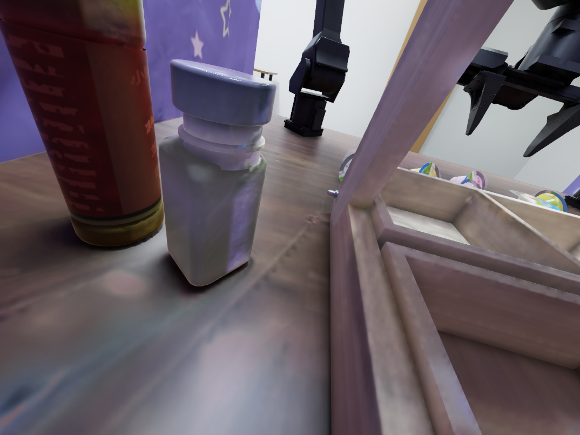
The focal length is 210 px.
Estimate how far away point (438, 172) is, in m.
0.310
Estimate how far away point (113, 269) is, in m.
0.116
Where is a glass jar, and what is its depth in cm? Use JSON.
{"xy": [212, 176], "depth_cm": 8.3}
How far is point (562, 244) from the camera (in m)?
0.240
